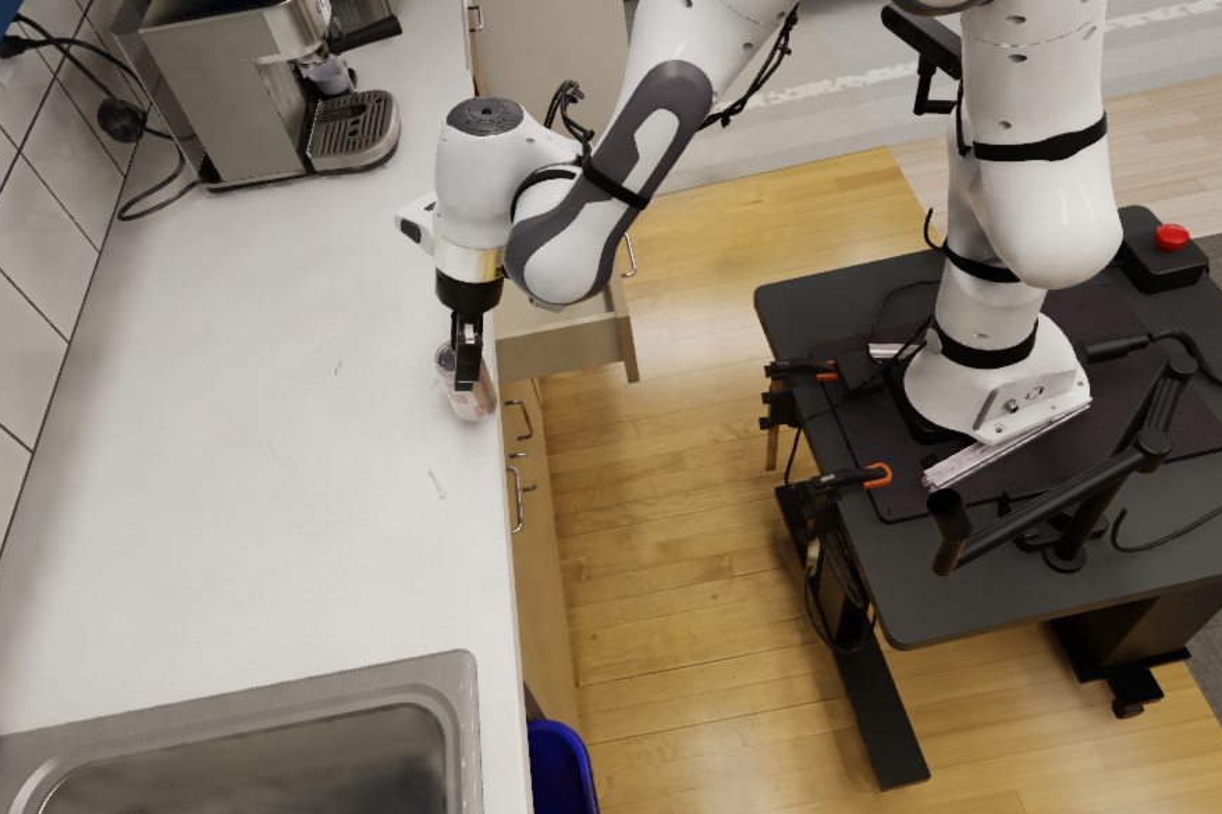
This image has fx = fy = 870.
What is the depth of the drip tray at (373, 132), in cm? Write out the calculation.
Actual size ≈ 15.6 cm
Opposite edges: (309, 141), (401, 125)
Apparent size = √((401 − 309)² + (141 − 125)²) = 93 px
Depth = focal length × actual size / apparent size = 870 × 15.6 / 93 = 145.9 cm
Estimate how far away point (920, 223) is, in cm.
244.8
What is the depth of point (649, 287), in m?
2.424
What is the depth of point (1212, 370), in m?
1.145
